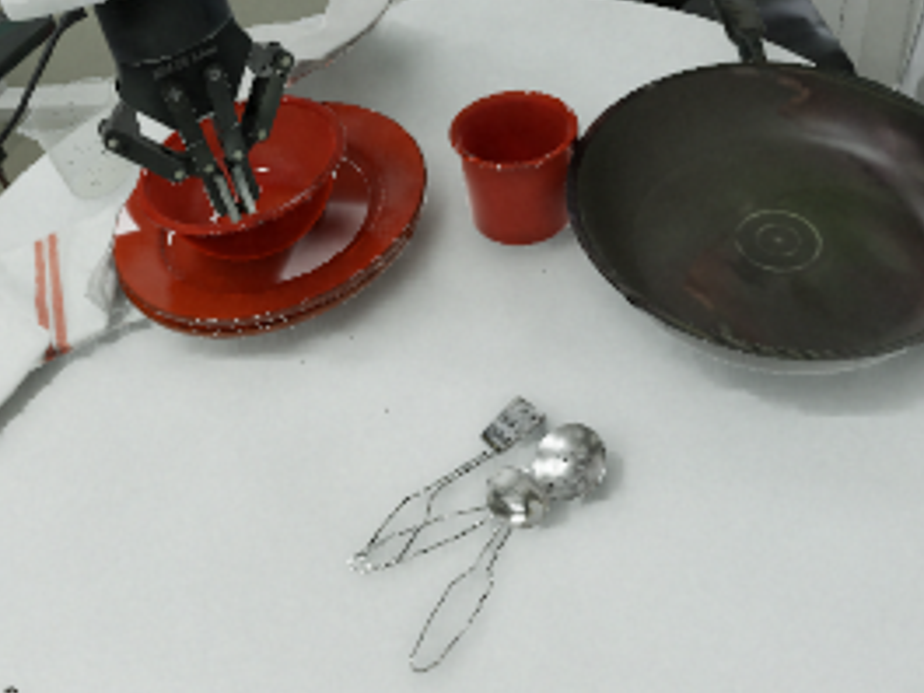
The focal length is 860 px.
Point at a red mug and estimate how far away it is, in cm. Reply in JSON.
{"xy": [509, 159], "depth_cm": 67.4}
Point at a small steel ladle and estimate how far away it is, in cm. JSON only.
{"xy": [519, 491], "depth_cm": 47.4}
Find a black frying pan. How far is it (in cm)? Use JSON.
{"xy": [838, 211], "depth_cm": 63.4}
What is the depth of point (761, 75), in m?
0.693
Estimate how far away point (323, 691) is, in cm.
40.1
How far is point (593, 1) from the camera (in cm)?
90.4
